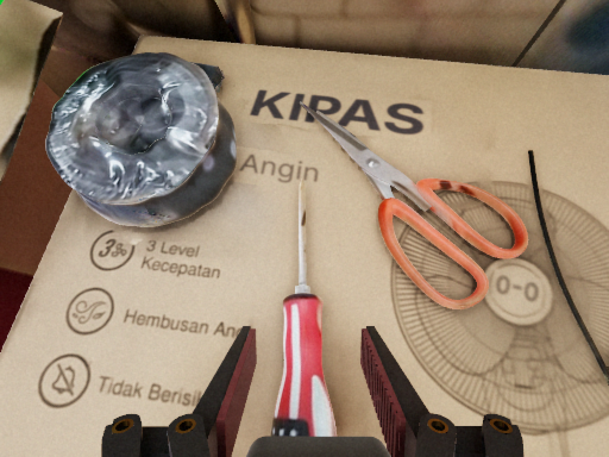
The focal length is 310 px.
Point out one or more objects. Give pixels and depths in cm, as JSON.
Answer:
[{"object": "american-flag screwdriver", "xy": [299, 379], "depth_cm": 19.9}, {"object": "black cable tie", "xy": [575, 310], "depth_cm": 24.1}, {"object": "black roll", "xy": [126, 143], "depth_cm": 24.0}, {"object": "orange scissors", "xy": [374, 167], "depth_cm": 27.9}]

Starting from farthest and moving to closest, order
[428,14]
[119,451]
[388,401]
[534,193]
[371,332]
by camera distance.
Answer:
[428,14], [534,193], [371,332], [388,401], [119,451]

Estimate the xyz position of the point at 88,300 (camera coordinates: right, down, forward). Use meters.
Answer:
(-0.169, 0.056, 0.245)

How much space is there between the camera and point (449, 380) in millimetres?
227

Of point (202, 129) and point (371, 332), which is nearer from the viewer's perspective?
point (371, 332)

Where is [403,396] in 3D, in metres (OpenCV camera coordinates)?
(0.037, 0.063, 0.117)

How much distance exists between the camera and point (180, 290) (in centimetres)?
24.8

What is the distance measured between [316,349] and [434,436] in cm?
12.3

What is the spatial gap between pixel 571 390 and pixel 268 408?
0.714 ft

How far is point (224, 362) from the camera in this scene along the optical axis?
0.140 m

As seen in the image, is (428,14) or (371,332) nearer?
(371,332)

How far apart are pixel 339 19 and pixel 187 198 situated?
0.237m

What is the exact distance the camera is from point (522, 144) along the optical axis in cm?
29.7

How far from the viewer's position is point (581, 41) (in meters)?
0.330

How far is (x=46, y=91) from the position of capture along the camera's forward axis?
409 millimetres

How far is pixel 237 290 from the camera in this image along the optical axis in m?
0.248

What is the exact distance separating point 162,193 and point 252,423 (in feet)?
0.565

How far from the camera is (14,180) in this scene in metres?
0.357
